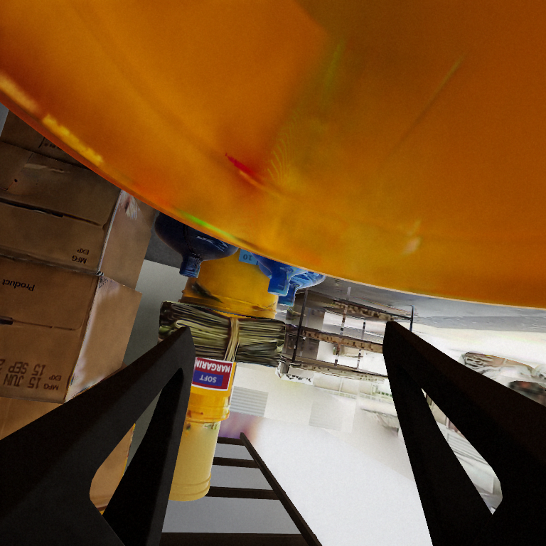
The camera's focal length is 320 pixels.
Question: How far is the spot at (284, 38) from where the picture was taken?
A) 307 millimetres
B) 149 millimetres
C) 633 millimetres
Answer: A

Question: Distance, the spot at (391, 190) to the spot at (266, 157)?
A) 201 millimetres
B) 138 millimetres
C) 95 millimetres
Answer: B

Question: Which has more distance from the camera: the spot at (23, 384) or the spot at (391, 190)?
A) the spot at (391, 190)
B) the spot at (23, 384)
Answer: B

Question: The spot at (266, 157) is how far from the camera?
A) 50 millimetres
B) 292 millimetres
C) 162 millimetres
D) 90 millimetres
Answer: B

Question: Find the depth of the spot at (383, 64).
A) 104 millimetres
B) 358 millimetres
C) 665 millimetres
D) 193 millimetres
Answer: B

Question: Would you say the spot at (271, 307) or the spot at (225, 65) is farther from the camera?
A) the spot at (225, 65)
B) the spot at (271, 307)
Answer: B

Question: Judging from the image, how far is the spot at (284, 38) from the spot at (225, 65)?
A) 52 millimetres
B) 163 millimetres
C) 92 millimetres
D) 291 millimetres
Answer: C

